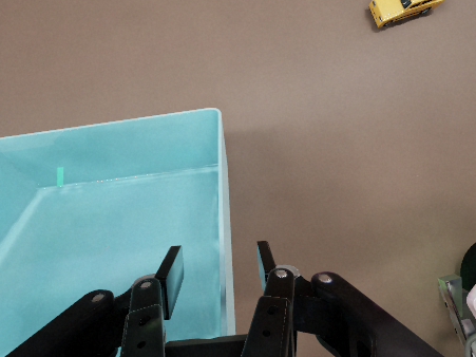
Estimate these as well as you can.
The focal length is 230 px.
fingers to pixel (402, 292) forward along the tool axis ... 200mm
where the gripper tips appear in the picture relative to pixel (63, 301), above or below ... above
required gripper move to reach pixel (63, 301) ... 172mm to the left, then 92mm down, then 94mm forward
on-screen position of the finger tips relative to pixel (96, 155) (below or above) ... below
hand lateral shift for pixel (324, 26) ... 173mm to the right
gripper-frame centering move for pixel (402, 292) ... 278mm to the right, then 161mm down
